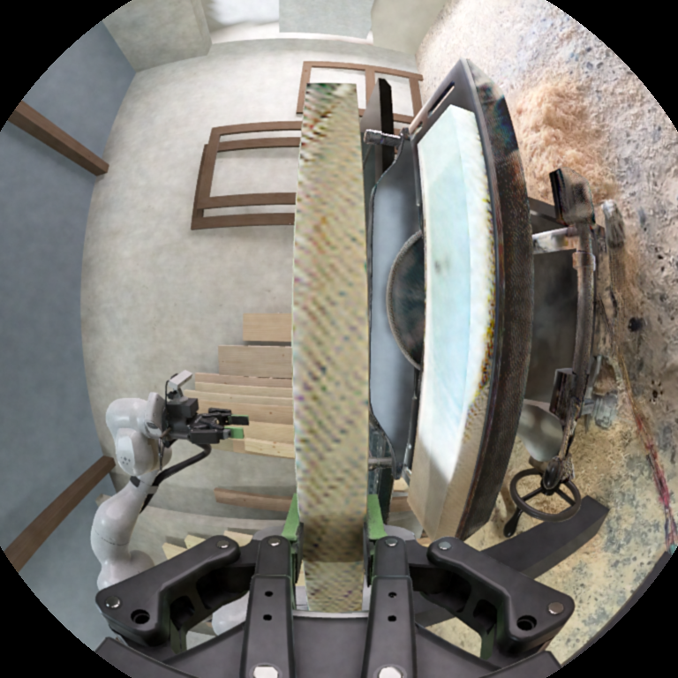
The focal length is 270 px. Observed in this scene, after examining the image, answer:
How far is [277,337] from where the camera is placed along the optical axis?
1922mm

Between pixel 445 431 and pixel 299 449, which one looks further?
pixel 445 431

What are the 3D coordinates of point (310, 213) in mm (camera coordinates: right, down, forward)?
(-12, -51, 104)

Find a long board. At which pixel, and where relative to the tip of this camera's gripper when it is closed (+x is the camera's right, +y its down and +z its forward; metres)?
[327, 461], offset (-0.002, -0.042, -0.024)

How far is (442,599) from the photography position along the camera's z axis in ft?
0.20

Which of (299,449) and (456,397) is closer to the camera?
(299,449)

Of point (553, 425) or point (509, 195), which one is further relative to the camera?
point (553, 425)

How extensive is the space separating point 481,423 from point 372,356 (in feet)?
0.61

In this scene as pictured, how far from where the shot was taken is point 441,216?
24.4cm

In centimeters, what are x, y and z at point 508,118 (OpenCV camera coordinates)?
(18.7, -24.3, 19.1)

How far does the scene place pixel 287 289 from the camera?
1966 mm

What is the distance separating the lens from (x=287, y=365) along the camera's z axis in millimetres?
1926

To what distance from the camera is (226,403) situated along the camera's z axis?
1855mm

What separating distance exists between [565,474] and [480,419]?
36.0cm

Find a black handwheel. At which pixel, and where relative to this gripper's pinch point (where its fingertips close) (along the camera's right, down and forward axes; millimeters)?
(509, 525), offset (334, 273, 249)

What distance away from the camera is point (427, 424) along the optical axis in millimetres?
283

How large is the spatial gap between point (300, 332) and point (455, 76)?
36.0cm

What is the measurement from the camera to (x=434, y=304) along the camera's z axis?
0.27 meters

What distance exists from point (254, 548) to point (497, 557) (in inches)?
33.34
